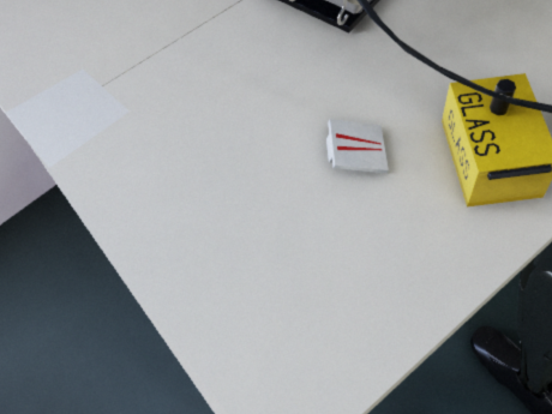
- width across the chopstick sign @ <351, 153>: 5.2cm
